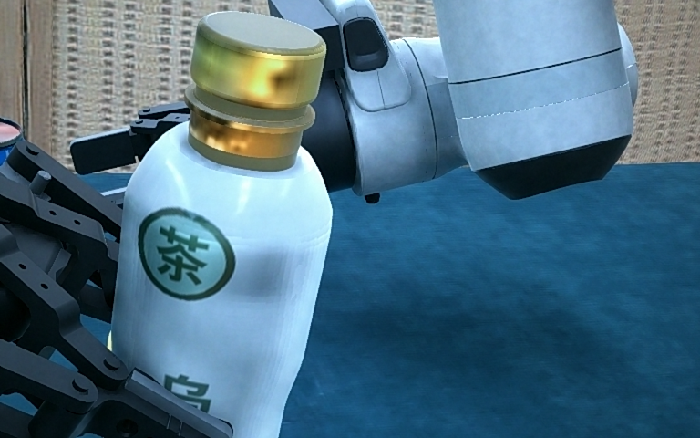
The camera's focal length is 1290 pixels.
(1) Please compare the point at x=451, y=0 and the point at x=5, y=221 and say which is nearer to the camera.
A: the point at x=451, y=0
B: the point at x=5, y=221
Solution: B
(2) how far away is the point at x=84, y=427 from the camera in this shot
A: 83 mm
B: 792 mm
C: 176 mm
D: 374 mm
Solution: D
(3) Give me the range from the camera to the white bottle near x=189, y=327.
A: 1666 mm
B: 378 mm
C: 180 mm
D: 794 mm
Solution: B
